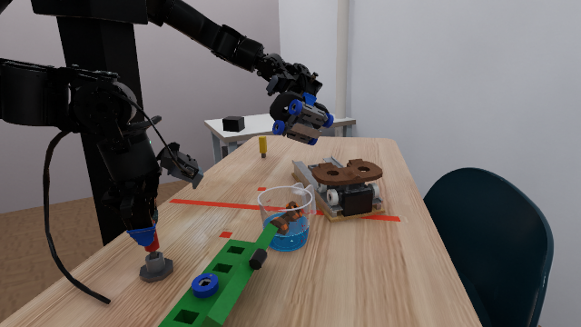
The estimated depth of the grey stand seen at (165,265) from the camera is 445 mm.
Measured from the camera, the closer of the green box seen at (192,311) and point (93,268) is the green box seen at (192,311).
The depth offset of point (109,40) relative to the blue wheel seen at (210,285) is 194 mm.
The depth of the brown slab seen at (349,183) is 563 mm.
As the crow flies, the brown slab seen at (349,183) to point (521,104) is 987 mm.
The clear beaker seen at (270,209) lies at roughly 524 mm from the camera.
The camera sees point (34,291) at a depth of 1463 mm.
